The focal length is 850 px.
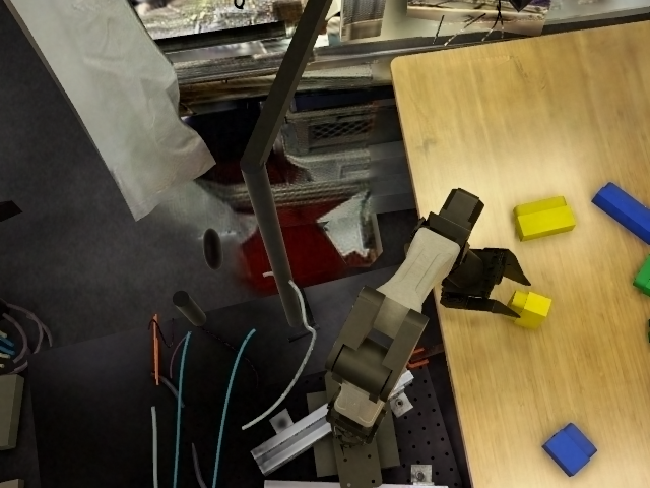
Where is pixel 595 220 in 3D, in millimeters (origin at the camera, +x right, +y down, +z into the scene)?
(484, -43, 1518)

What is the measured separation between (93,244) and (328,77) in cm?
87.6

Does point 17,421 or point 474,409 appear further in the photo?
point 17,421

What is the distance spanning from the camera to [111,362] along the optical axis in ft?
5.042

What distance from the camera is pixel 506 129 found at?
1.584 meters

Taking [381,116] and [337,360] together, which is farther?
[381,116]

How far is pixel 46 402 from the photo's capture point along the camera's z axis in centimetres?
151.7

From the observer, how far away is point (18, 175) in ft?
8.040

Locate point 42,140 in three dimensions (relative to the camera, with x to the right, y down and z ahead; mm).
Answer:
(-829, -302, 2486)

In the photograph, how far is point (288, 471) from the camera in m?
1.449

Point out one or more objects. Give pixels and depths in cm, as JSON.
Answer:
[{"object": "long blue block", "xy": [630, 208], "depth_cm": 148.8}, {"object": "yellow block", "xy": [524, 306], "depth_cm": 137.1}, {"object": "small blue block", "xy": [572, 456], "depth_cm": 135.1}]

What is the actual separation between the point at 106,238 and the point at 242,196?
15.64 inches

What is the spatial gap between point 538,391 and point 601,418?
0.109 m

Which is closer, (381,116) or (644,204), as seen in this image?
(644,204)

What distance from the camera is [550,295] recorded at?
1474 millimetres

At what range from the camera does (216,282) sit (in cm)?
232.2

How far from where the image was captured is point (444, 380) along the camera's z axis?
1505 millimetres

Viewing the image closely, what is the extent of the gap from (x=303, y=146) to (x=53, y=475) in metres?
1.015
